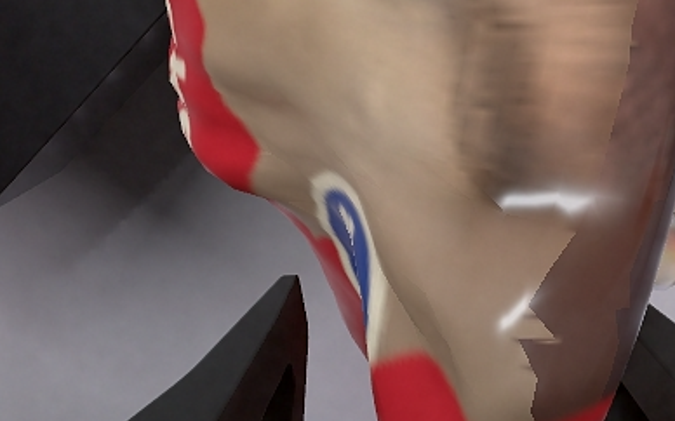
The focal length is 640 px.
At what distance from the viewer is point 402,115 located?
70 mm

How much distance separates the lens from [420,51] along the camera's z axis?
0.068 meters

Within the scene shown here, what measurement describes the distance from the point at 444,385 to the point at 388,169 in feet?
0.081

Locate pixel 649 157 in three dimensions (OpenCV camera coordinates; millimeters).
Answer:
(32, -5, 63)

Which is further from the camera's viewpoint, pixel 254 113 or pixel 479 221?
pixel 254 113

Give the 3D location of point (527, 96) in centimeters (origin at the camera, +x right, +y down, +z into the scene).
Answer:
(2.0, -1.2, 6.6)

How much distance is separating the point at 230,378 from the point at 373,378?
0.017 m

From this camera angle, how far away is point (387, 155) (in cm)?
7.4

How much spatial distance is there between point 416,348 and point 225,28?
4.9cm

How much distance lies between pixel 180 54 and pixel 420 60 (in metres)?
0.053

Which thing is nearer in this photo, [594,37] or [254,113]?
[594,37]

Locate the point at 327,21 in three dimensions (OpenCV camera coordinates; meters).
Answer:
(-0.001, -0.021, 0.071)

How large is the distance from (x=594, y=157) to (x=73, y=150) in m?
1.058

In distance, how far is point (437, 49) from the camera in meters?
0.067

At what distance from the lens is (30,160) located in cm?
85.6

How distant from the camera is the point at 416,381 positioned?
0.230ft

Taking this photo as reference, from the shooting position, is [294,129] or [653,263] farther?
[294,129]

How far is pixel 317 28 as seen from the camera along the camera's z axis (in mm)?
72

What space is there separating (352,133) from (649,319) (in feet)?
0.152

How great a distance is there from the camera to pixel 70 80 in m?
0.806

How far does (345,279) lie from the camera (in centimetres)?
11.3
